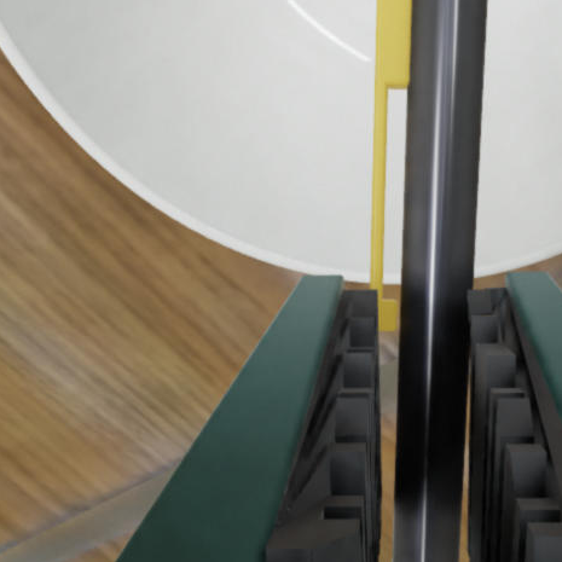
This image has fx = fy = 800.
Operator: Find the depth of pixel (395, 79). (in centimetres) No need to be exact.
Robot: 7cm
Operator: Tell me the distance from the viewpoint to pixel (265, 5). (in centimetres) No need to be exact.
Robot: 18cm
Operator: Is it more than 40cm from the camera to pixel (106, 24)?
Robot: no
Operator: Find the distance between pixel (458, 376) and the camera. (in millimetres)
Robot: 75mm
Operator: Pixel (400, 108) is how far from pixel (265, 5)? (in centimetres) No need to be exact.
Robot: 4cm
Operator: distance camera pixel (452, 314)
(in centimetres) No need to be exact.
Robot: 7cm
